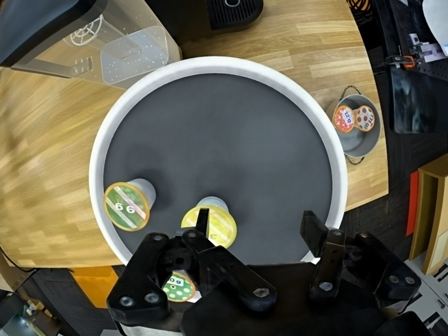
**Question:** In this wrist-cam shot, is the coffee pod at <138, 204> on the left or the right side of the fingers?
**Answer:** left

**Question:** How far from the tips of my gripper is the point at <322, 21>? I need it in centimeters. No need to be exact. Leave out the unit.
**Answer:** 43

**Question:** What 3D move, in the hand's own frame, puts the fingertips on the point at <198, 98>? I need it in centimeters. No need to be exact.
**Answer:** 5 left, then 10 up, then 5 forward

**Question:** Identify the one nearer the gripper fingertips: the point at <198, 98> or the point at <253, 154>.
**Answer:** point at <253, 154>

